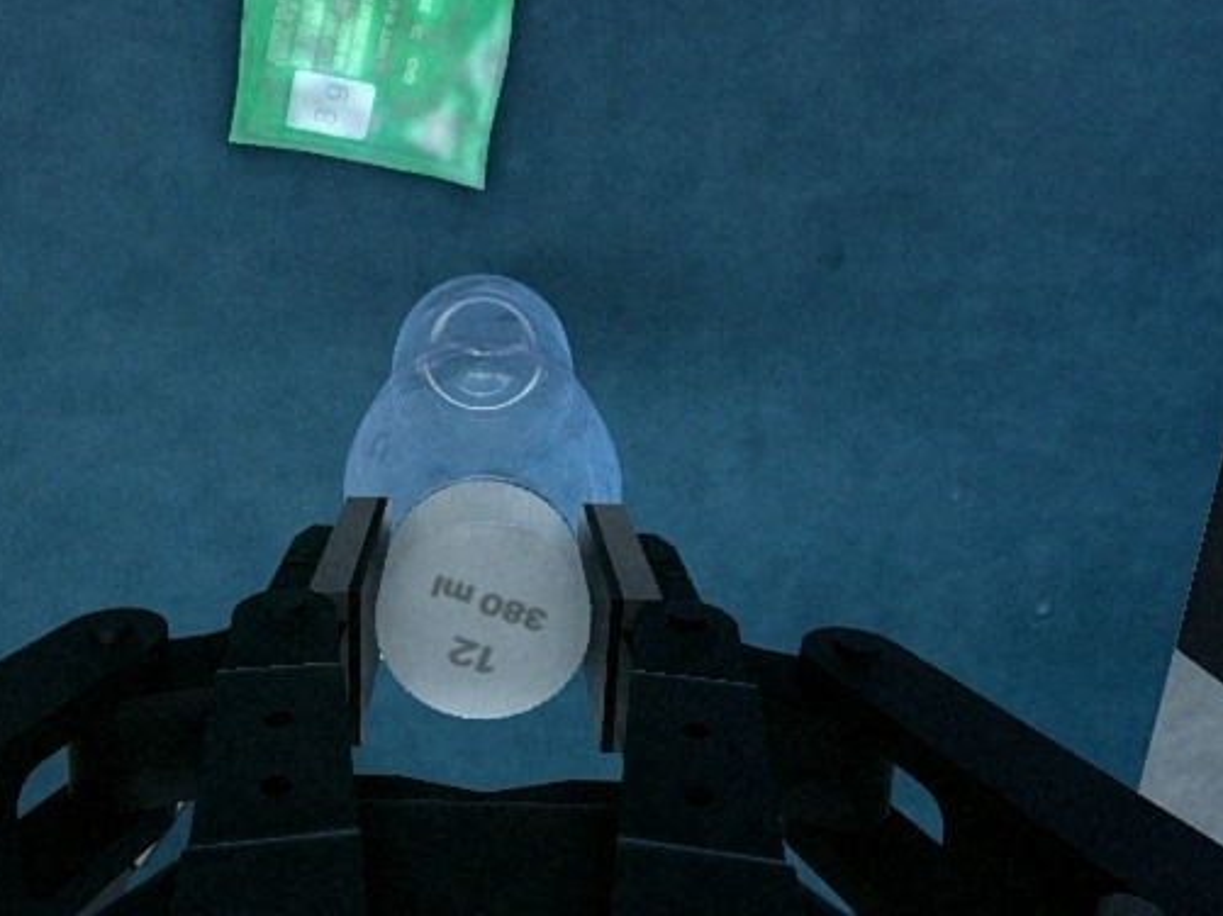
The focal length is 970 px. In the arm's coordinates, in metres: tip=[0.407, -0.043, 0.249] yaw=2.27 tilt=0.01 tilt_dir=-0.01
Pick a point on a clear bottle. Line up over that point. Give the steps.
Clear bottle: at (490, 369)
Where the gripper would land: (487, 349)
Gap right in the picture ≈ 0.001 m
Gap up in the picture ≈ 0.024 m (measured in the arm's xy plane; from this camera angle, the point appears below the landing spot)
Picture right, in the arm's axes = (cos(yaw), sin(yaw)) = (cos(2.27), sin(2.27)) = (-0.644, 0.765)
Picture up, in the arm's axes = (-sin(yaw), cos(yaw)) = (-0.765, -0.644)
Move = gap right · picture right + gap up · picture up = 0.001 · (-0.644, 0.765) + 0.024 · (-0.765, -0.644) = (-0.019, -0.015) m
New position = tip + move = (0.407, -0.043) + (-0.019, -0.015) = (0.388, -0.058) m
Distance to move = √((-0.019)² + (-0.015)²) = 0.024 m
Lined up to begin with (within 0.02 m)? 0.024 ≥ 0.02, so no
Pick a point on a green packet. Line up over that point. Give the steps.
Green packet: at (429, 30)
Where the gripper would land: (487, 349)
Gap right in the picture ≈ -0.024 m
Gap up in the picture ≈ 0.102 m
Picture right, in the arm's axes = (cos(yaw), sin(yaw)) = (cos(2.27), sin(2.27)) = (-0.644, 0.765)
Picture up, in the arm's axes = (-sin(yaw), cos(yaw)) = (-0.765, -0.644)
Move = gap right · picture right + gap up · picture up = -0.024 · (-0.644, 0.765) + 0.102 · (-0.765, -0.644) = (-0.063, -0.084) m
New position = tip + move = (0.407, -0.043) + (-0.063, -0.084) = (0.344, -0.127) m
Distance to move = √((-0.063)² + (-0.084)²) = 0.105 m
Lined up to begin with (within 0.02 m)? 0.105 ≥ 0.02, so no
